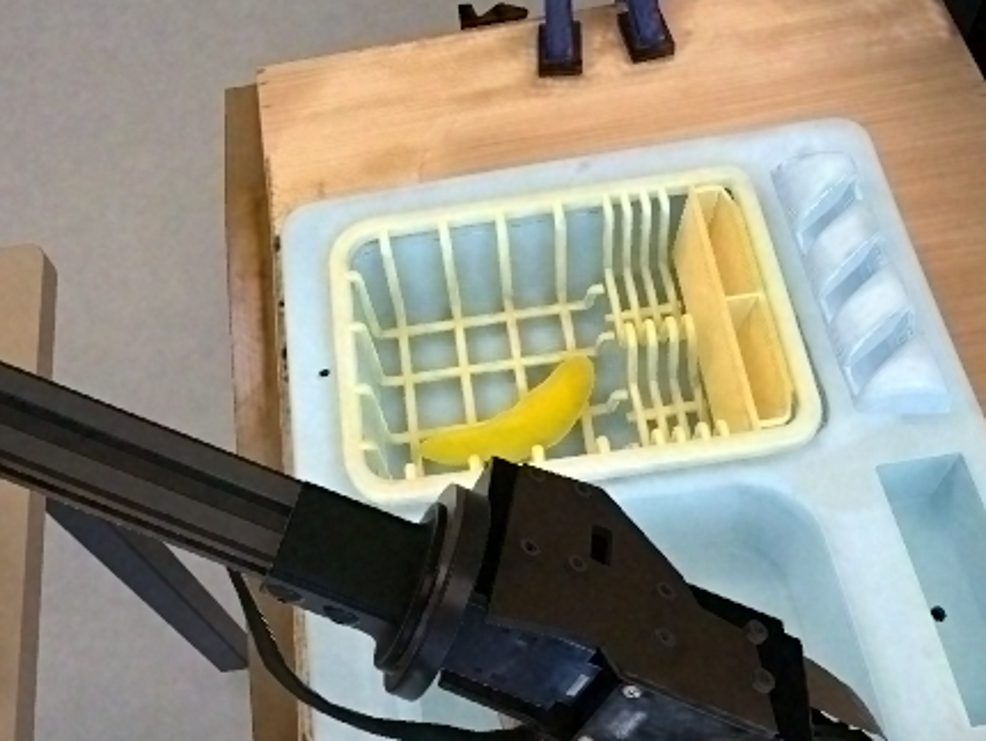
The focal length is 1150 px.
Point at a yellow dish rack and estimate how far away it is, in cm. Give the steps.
Position in the image: (739, 260)
Edge pixels: (335, 368), (790, 303)
Size in pixels = √((790 − 335)² + (368 − 303)²) = 460 px
True size ≈ 18.1 cm
Depth = focal length × true size / size in pixels = 1150 × 18.1 / 460 = 45.2 cm
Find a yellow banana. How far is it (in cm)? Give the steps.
Position in the image: (574, 375)
Edge pixels: (454, 463), (593, 382)
Size in pixels = √((593 − 454)² + (463 − 382)²) = 161 px
True size ≈ 6.8 cm
Depth = focal length × true size / size in pixels = 1150 × 6.8 / 161 = 48.6 cm
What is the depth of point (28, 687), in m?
0.538
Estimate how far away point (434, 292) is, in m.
0.530
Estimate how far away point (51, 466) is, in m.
0.246
